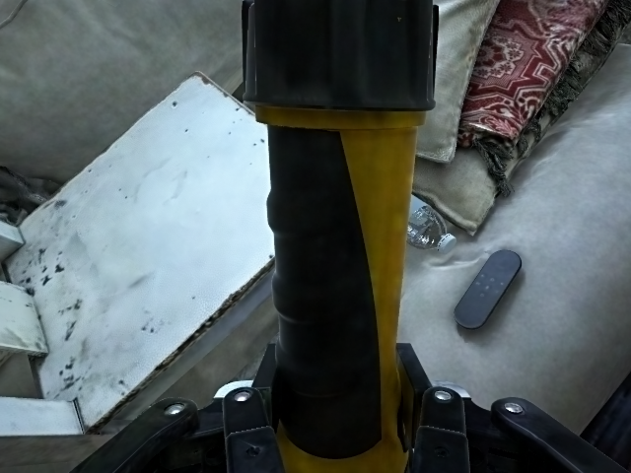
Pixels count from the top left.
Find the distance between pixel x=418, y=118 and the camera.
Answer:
I'd estimate 93 mm.
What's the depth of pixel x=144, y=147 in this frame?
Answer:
Depth: 404 mm.
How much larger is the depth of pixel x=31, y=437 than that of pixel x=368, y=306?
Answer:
I'd say 134 mm.
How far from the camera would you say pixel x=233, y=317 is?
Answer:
It's roughly 316 mm from the lens.
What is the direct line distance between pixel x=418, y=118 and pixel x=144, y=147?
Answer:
Looks like 380 mm.
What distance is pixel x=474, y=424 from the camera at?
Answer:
106 mm from the camera.
